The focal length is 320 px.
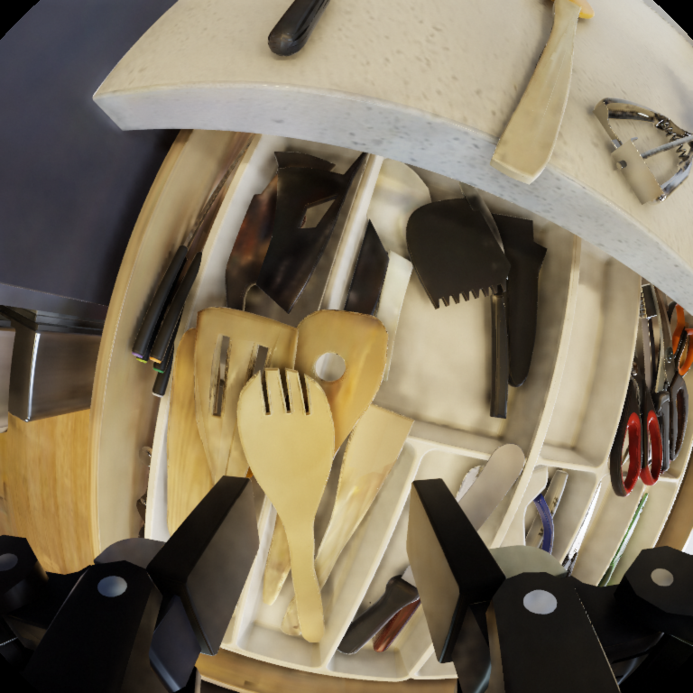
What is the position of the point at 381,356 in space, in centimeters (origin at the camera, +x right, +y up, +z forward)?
(2.1, -0.6, 19.4)

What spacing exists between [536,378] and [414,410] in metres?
0.107

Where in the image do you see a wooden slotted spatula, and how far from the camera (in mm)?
(298, 471), 196 mm

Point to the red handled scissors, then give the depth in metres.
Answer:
(639, 412), 0.211 metres

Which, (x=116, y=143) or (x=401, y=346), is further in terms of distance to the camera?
(x=401, y=346)

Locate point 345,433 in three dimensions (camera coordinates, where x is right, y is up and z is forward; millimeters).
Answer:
(-1, -56, 201)

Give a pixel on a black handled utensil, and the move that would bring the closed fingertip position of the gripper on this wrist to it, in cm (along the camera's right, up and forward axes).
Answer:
(494, 480), offset (11.2, -5.8, 13.3)

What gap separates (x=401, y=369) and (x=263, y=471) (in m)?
0.132

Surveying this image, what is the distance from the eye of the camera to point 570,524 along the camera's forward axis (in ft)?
0.711

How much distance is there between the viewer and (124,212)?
0.576 feet

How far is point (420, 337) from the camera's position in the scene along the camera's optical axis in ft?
0.834

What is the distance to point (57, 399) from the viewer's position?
0.573 ft

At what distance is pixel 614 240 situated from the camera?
0.124 meters

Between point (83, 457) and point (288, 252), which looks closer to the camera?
point (288, 252)

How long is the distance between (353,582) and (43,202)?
0.352 meters

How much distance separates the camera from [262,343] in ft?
0.617

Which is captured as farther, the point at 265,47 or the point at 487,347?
the point at 487,347

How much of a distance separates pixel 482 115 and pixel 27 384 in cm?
31.2

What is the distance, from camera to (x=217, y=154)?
21.2 cm

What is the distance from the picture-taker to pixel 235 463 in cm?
19.8
